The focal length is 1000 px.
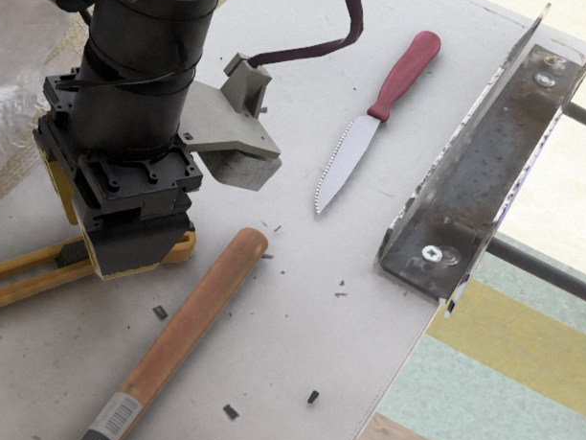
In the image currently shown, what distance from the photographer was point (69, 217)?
1.965 feet

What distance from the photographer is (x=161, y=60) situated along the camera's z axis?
0.472m

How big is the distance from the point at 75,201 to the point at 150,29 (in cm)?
11.2

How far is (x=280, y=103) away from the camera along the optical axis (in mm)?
716

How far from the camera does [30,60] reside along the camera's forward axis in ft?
1.977

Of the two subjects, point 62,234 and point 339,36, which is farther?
point 339,36

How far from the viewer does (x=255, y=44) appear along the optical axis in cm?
75.3

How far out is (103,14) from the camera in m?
0.466

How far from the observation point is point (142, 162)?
518 millimetres

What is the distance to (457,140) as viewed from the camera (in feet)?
2.238

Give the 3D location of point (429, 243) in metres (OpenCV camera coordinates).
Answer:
(0.087, 0.015, 0.645)

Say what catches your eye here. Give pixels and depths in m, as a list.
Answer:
- yellow utility knife [28, 268]: 0.583 m
- red handled serrated knife [375, 114]: 0.711 m
- dark metal rail [441, 239]: 0.649 m

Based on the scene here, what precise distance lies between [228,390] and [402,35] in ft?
1.147

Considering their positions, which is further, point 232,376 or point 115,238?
point 232,376

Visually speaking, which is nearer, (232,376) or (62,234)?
(232,376)

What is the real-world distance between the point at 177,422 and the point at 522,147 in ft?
1.062

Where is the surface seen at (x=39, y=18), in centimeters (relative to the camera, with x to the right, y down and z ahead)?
(-15.8, -12.6, 61.3)

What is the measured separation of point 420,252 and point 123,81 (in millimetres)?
250
